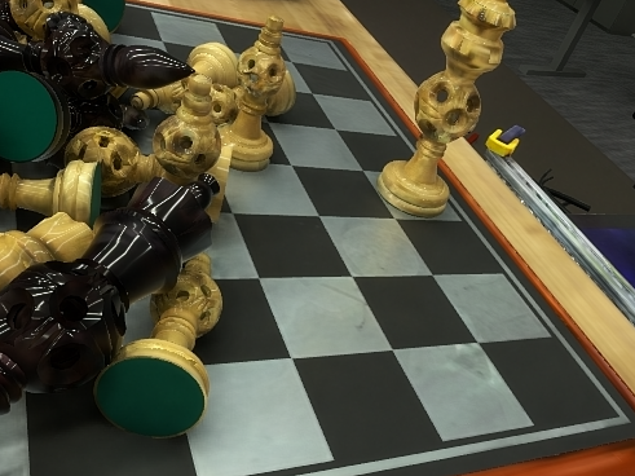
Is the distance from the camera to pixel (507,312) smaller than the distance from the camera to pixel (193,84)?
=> No
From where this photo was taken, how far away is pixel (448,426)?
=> 22 centimeters
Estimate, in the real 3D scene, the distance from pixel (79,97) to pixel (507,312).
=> 19 centimeters
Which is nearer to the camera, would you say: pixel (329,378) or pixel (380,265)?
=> Pixel (329,378)
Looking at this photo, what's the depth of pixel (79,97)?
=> 25 centimeters
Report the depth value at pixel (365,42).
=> 56 centimeters
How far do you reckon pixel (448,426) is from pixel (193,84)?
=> 14 centimeters
